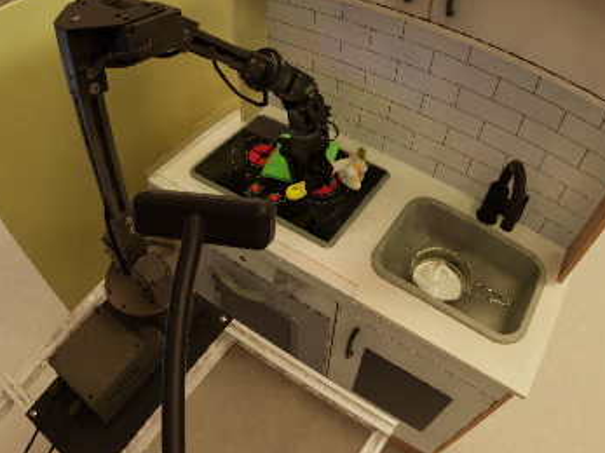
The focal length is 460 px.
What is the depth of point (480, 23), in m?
0.427
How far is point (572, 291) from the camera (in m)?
1.448
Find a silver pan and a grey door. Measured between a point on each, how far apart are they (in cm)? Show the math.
Silver pan: pixel (440, 277), depth ≈ 69.9 cm
Grey door: pixel (367, 361), depth ≈ 73.5 cm
Gap in the image plane ≈ 17.6 cm
Depth gap = 73.5 - 69.9 = 3.6 cm
Straight-line distance = √(gap in the image plane² + depth gap²) = √(17.6² + 3.6²) = 18.0 cm
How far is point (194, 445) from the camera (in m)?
1.130
